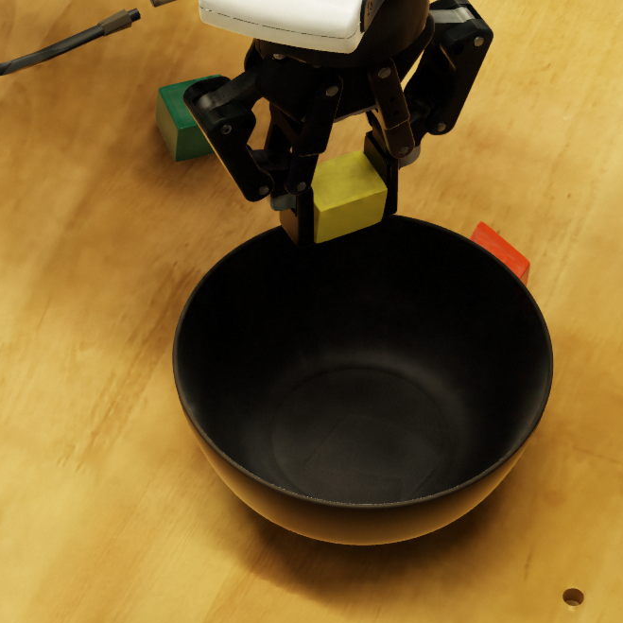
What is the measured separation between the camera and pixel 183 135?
1417 millimetres

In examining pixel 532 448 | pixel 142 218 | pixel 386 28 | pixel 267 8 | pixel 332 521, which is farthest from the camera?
pixel 142 218

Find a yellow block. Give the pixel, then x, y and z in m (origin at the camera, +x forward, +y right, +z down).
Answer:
(353,188), at (1.253, 0.018, -0.055)

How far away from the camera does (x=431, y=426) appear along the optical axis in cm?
131.9

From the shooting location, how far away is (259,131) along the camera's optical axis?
1.45 m

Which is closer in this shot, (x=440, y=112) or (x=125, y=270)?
(x=440, y=112)

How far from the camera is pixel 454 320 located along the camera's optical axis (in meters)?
1.33

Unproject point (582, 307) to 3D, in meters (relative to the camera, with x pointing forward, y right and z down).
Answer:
(1.374, 0.132, -0.002)

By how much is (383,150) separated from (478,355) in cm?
12.8

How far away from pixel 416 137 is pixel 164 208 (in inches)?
7.92

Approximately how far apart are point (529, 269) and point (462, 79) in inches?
7.22

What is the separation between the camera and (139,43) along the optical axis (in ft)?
4.87

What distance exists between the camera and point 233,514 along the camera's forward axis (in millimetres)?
1290

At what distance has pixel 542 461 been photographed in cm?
131.3

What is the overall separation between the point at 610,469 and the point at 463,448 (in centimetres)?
6.9

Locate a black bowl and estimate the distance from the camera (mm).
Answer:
(414, 377), 1338 mm

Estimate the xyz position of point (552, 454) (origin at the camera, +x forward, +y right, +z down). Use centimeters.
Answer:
(131.6, 11.3, 6.7)

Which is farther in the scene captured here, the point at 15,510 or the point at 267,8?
the point at 15,510

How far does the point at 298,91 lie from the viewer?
118.9 centimetres
